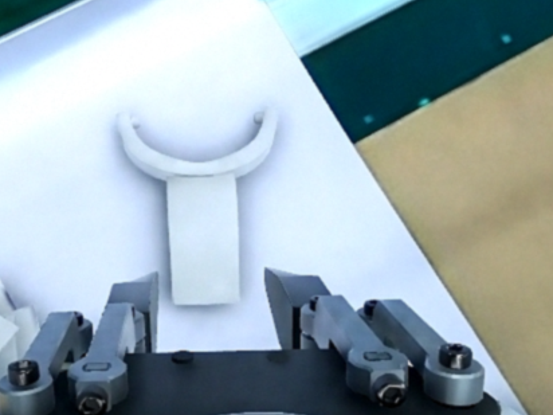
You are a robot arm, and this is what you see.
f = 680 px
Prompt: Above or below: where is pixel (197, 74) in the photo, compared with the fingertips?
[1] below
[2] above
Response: [2] above

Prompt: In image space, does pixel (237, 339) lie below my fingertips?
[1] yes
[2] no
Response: [1] yes

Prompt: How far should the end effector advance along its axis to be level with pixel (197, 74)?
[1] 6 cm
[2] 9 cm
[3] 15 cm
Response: [2] 9 cm

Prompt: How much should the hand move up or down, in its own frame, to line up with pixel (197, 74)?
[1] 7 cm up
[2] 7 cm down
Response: [1] 7 cm up

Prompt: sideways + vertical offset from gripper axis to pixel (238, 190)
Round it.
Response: 2 cm to the right, 2 cm up.

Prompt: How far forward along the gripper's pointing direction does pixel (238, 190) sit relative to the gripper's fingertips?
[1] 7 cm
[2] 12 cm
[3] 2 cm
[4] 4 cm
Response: [1] 7 cm

